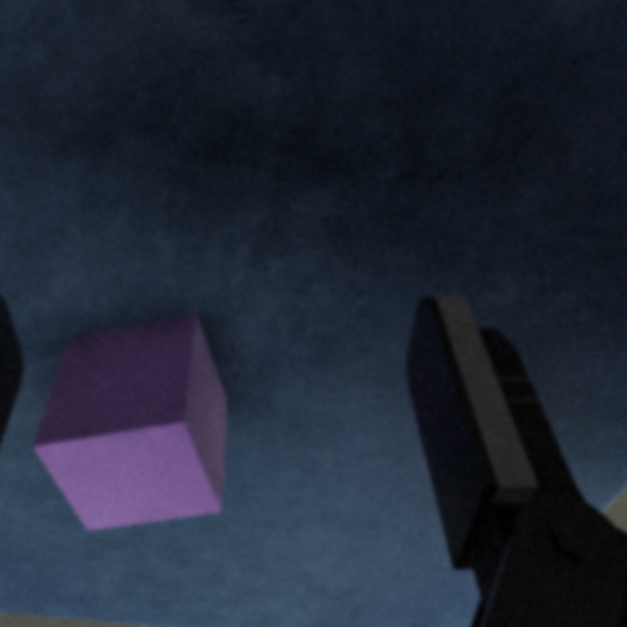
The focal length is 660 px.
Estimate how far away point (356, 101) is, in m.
0.20
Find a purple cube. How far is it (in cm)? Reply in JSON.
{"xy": [125, 433], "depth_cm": 20.7}
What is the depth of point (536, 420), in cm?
9.6
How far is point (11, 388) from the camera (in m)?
0.12
